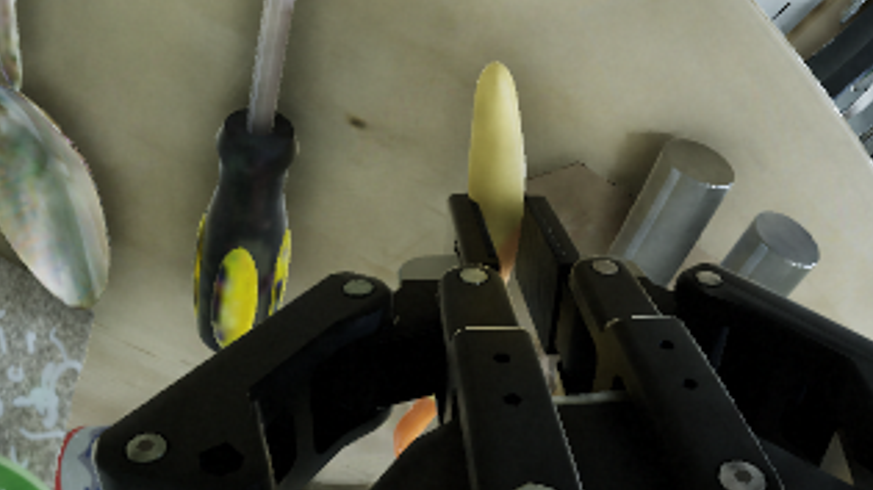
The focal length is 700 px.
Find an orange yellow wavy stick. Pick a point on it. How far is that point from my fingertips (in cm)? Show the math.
Where the fingertips would meet: at (493, 231), depth ≈ 16.7 cm
Orange yellow wavy stick: at (497, 206), depth ≈ 15.5 cm
Forward = object depth − fingertip depth = 15.5 − 16.7 = -1.2 cm
Right of the fingertips ≈ -0.1 cm
Down from the fingertips ≈ -0.6 cm
Total distance = √(forward² + right² + down²) = √((-1.2)² + (-0.1)² + (-0.6)²) = 1.3 cm
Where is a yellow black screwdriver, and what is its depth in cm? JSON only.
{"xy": [248, 184], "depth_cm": 17.3}
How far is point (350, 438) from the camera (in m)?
0.119
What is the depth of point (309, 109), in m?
0.181
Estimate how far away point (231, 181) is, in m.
0.175
